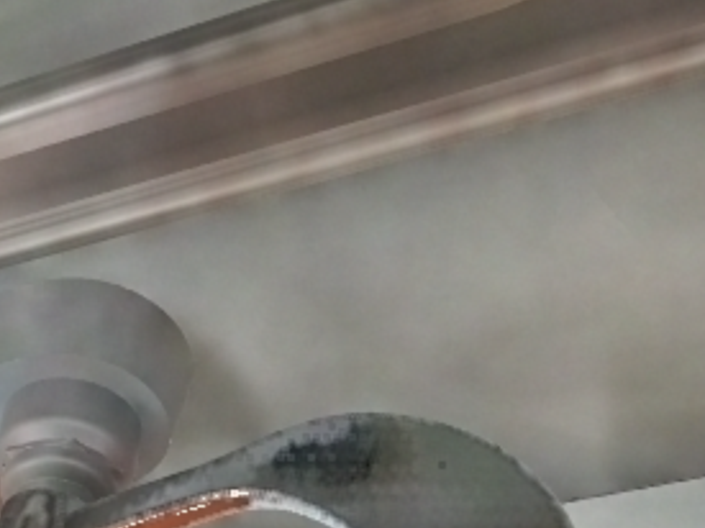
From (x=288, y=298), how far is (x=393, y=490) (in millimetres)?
81

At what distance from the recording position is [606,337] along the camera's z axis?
0.226 meters

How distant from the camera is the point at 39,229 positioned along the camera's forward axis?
190mm

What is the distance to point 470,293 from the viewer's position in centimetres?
21.5

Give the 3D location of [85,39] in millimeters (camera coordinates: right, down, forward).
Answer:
(-56, -46, 190)

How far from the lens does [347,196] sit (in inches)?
7.76

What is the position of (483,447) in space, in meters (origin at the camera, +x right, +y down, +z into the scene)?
(0.020, 0.029, 0.138)

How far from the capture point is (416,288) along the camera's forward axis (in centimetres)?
21.3

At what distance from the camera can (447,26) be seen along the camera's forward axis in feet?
0.571

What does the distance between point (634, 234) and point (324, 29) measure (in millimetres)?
86

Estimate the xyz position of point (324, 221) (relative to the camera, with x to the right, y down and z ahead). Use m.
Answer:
(-0.007, -0.009, 0.200)

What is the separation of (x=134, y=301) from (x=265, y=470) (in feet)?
0.220

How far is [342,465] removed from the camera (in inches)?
5.84

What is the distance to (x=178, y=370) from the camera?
209 millimetres

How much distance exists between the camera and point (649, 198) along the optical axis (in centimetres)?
20.4

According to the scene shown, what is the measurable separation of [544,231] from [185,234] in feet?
0.264

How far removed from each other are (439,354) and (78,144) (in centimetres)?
10.1
